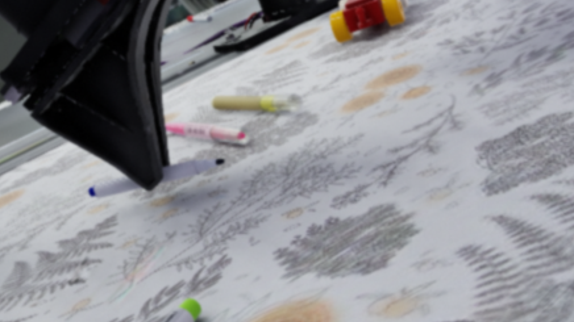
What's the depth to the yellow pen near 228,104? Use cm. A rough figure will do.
59 centimetres
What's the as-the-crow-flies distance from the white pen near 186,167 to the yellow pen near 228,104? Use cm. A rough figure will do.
16 centimetres
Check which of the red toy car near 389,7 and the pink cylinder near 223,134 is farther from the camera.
the red toy car
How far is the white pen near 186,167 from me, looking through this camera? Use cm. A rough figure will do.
44 centimetres
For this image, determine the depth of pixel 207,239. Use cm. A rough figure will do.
37 centimetres
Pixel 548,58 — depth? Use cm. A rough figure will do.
43 centimetres
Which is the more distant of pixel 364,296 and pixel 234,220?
pixel 234,220
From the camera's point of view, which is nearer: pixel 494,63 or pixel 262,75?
pixel 494,63
